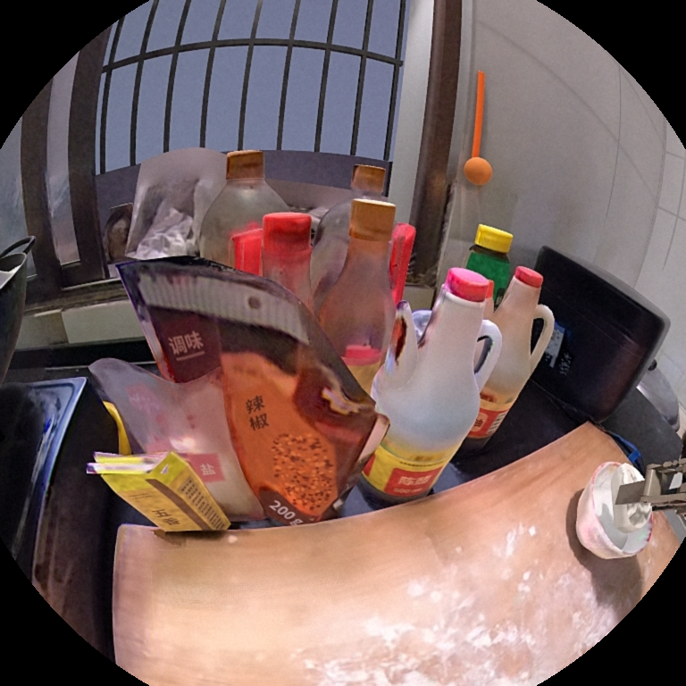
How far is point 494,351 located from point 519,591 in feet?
0.739

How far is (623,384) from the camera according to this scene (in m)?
0.251

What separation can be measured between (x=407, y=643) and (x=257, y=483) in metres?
0.185

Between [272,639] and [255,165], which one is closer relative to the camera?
[272,639]

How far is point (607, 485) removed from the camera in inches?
7.00

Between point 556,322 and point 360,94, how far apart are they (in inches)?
32.30

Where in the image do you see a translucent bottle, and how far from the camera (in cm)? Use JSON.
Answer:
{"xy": [434, 396], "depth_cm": 16.4}

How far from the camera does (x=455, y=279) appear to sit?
0.139 meters

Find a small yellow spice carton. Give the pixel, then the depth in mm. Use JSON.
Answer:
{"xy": [158, 488], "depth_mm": 122}

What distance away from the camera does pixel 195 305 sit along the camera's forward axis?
0.137m

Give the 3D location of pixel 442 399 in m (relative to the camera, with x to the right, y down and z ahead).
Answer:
(0.064, 0.036, 0.163)

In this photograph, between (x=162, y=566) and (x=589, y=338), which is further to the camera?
(x=589, y=338)

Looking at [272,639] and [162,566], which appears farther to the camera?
[162,566]

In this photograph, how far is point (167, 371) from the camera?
0.528 ft

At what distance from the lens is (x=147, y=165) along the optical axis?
344 millimetres

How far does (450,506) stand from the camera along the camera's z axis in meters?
0.214

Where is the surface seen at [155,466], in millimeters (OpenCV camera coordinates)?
(-102, 67, 113)

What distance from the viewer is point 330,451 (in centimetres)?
15.6
